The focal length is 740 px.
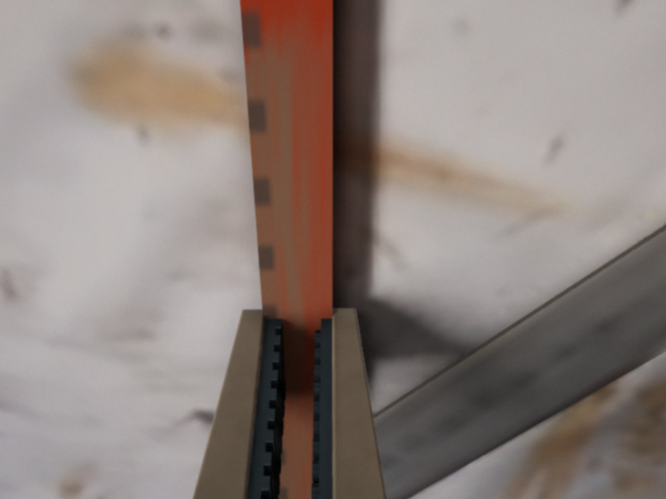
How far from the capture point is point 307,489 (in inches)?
6.39

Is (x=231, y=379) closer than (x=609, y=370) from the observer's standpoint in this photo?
Yes

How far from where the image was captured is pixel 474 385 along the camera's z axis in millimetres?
153

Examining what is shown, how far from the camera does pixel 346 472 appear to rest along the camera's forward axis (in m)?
0.105

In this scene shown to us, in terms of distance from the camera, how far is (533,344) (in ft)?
0.480

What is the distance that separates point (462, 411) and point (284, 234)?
0.062 m

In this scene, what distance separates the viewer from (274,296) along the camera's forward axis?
0.425 feet

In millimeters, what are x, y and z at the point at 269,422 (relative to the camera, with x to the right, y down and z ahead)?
(-10, 27, 114)

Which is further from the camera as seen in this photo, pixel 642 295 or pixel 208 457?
pixel 642 295

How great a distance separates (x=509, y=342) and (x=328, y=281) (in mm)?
42

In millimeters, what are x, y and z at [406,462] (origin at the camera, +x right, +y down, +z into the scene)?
(17, 48, 168)

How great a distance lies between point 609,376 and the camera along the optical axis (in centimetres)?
15.2

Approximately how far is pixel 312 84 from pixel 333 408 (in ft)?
0.161

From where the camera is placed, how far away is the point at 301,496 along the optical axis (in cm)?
16.4

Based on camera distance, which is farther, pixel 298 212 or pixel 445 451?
pixel 445 451

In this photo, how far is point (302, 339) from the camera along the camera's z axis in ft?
0.446

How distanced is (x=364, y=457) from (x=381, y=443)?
5.8 cm

